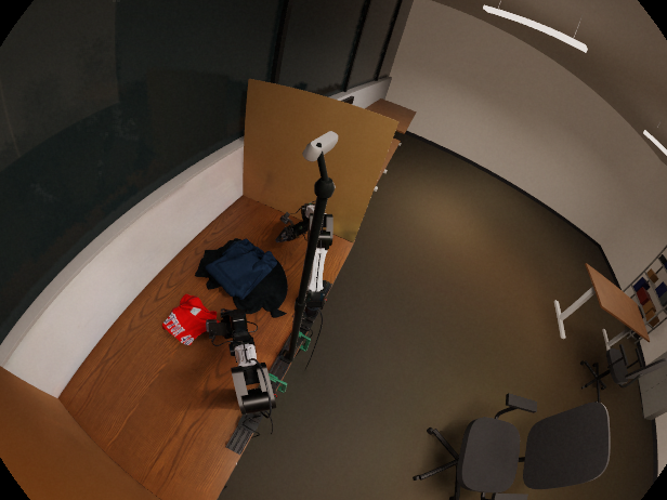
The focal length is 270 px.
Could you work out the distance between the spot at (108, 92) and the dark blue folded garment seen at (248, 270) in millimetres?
964 millimeters.

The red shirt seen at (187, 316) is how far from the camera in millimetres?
1025 millimeters.

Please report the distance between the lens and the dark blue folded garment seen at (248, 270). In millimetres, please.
1219 millimeters.

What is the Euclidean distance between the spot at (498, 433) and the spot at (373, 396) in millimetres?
910 millimeters.

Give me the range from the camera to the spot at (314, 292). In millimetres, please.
1120 millimeters.

